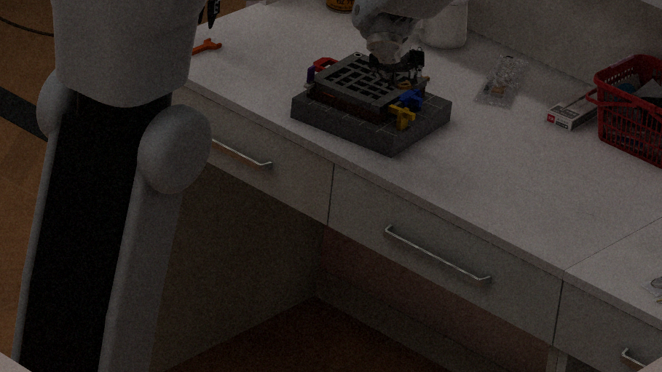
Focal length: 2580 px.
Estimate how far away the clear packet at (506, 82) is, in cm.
499.9
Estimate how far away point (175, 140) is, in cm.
404.2
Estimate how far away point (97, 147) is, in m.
4.102
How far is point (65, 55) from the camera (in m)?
4.027
